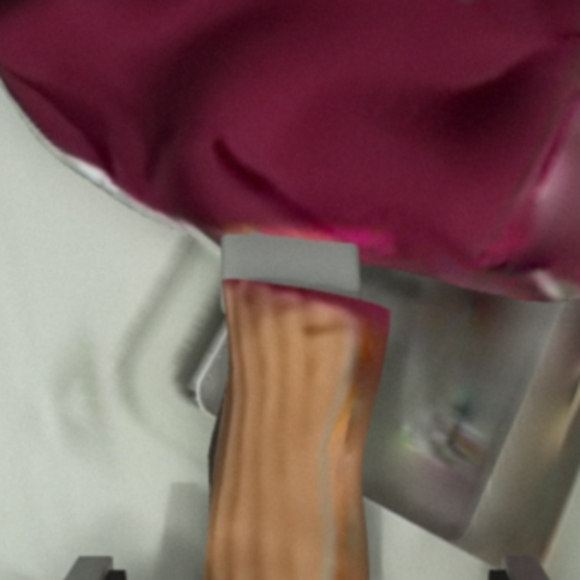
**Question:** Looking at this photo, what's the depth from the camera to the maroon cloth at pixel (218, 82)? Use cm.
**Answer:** 10.4 cm

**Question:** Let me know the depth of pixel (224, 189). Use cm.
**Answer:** 10.6 cm

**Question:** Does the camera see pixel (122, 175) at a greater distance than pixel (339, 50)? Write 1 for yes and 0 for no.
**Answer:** 1

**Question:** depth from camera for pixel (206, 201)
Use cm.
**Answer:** 10.9 cm

